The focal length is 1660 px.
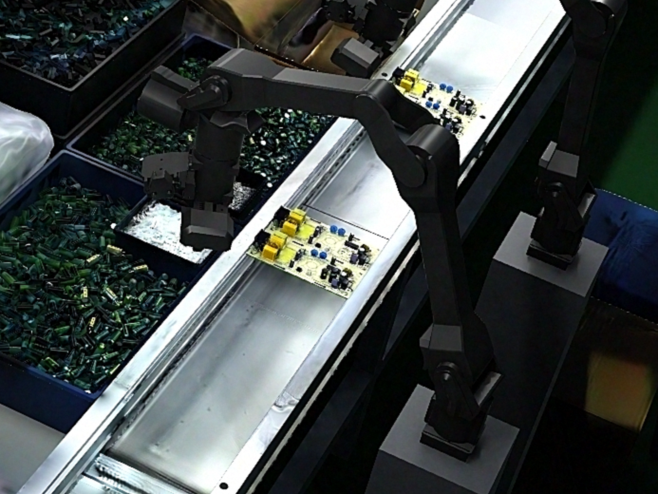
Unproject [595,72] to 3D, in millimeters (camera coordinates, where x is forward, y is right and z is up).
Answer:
(2207, 355, 232)

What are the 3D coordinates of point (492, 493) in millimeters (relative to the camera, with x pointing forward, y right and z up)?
(2081, 205, -309)

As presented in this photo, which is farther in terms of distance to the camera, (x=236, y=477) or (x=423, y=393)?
(x=423, y=393)

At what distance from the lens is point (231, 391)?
201.5 centimetres

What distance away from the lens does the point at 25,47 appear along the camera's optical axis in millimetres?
2282

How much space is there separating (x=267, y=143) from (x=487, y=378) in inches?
23.22

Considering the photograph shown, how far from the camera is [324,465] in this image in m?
2.95

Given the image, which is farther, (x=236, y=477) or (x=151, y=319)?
(x=151, y=319)

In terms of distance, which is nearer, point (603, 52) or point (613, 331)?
point (603, 52)

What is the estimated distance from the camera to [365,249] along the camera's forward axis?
219.0 centimetres

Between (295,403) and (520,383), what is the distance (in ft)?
2.00

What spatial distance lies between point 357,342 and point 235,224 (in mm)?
1086

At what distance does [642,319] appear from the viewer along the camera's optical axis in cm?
296.3

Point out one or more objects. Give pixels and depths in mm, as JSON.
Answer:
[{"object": "cream circuit board", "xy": [289, 237], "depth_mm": 2190}, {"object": "dark blue capacitor bin", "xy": [60, 399], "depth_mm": 1896}, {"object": "metal rail", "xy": [391, 256], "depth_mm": 2198}]

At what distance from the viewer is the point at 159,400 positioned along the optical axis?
197.6 centimetres

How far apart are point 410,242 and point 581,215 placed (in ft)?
0.82

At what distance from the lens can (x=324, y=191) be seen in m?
2.39

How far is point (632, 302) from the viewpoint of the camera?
303.1 cm
